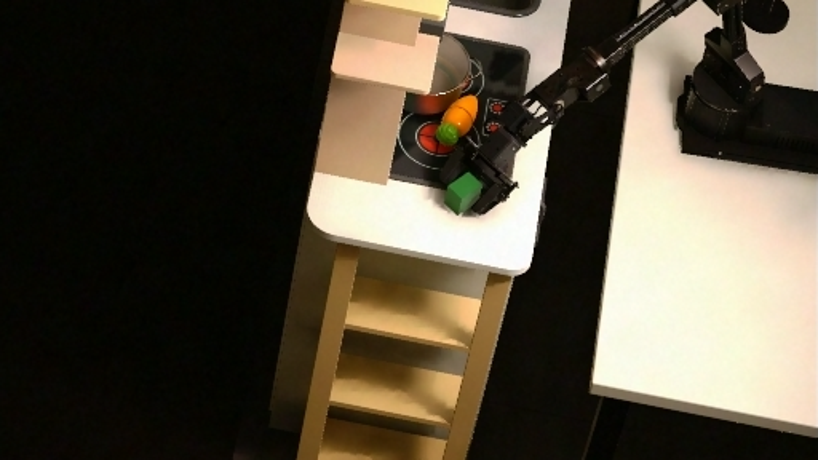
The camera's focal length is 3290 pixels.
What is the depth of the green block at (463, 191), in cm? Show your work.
Real size ≈ 5.3 cm
Opposite edges: (448, 207), (476, 179)
Size in the image = √((476 - 448)² + (207 - 179)²) = 40 px
Distance from the camera = focal length × real size / size in the image = 3290 × 5.3 / 40 = 435.9 cm
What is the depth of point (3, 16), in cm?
507.6
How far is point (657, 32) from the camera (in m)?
4.643
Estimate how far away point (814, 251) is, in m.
4.418
